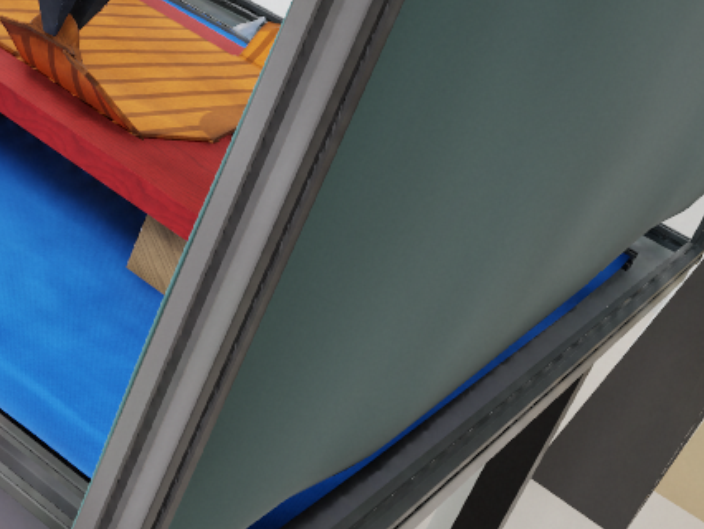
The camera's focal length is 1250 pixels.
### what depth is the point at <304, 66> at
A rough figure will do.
Roughly 31 cm from the viewpoint.

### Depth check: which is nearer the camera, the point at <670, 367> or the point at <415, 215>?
The point at <415, 215> sits closer.

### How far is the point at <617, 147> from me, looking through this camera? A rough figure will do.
Its depth is about 82 cm.

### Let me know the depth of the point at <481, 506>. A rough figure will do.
About 157 cm.

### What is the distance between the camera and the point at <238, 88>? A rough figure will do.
107 cm or so.

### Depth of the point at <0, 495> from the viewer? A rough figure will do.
Around 60 cm.

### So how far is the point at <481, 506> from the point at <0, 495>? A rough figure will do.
About 104 cm, straight-line.

